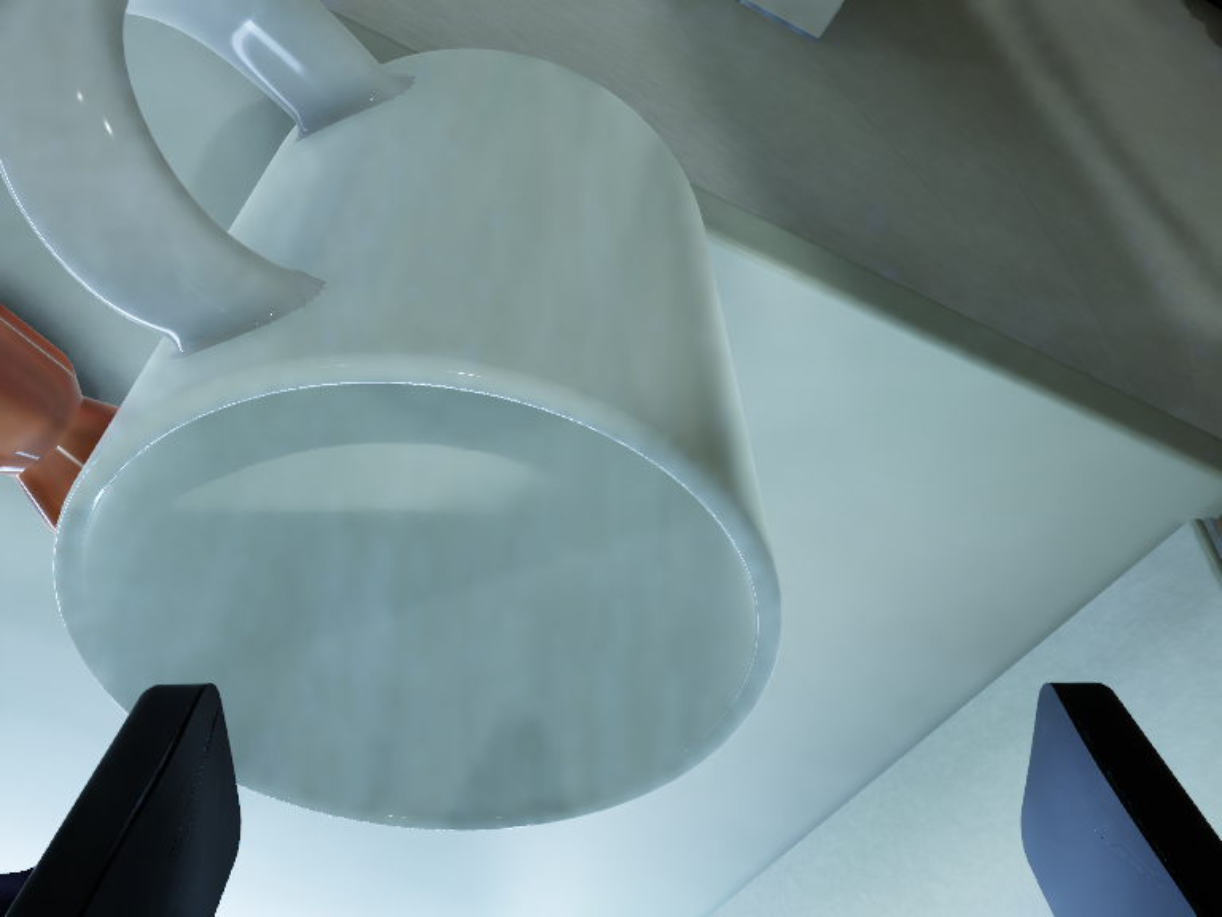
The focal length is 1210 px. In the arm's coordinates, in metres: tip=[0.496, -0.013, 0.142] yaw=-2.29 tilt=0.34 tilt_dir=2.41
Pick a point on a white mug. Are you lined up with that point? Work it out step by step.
White mug: at (416, 387)
Going straight down, the gripper lands at: (624, 218)
Gap right in the picture ≈ -0.043 m
Gap up in the picture ≈ -0.036 m
Picture right, in the arm's axes = (cos(yaw), sin(yaw)) = (cos(-2.29), sin(-2.29)) = (-0.659, -0.752)
Picture up, in the arm's axes = (-sin(yaw), cos(yaw)) = (0.752, -0.659)
Move = gap right * picture right + gap up * picture up = -0.043 * (-0.659, -0.752) + (-0.036) * (0.752, -0.659) = (0.001, 0.056) m
Target = tip + move = (0.496, -0.013) + (0.001, 0.056) = (0.497, 0.043) m
Length of the move = sqrt(0.001^2 + 0.056^2) = 0.056 m
Lined up (within 0.02 m)? 0.056 >= 0.02, so no
